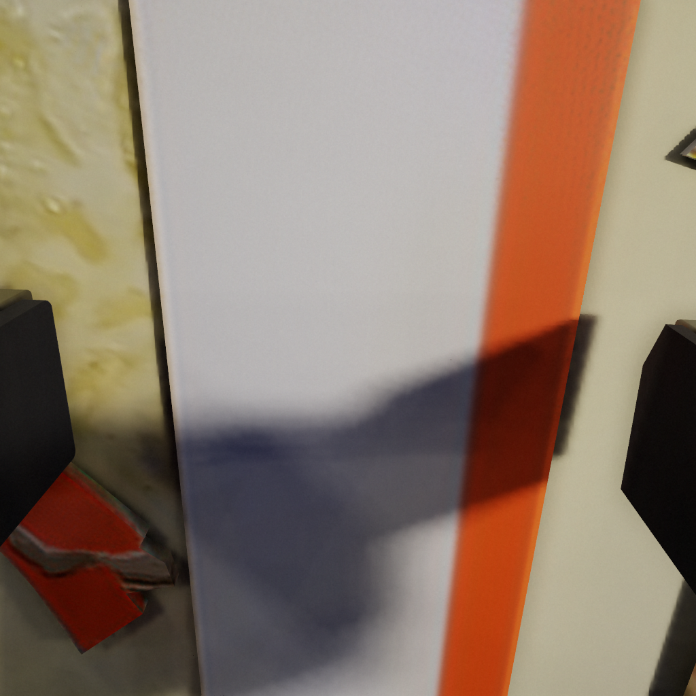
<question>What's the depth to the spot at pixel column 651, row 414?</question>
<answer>7.0 centimetres</answer>
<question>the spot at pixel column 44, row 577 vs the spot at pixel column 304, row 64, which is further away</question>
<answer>the spot at pixel column 44, row 577</answer>
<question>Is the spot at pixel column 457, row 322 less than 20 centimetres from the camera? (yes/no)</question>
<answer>yes</answer>
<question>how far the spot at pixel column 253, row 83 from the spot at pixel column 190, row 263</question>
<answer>2.4 centimetres</answer>
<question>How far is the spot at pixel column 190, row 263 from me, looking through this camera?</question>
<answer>7.7 centimetres</answer>
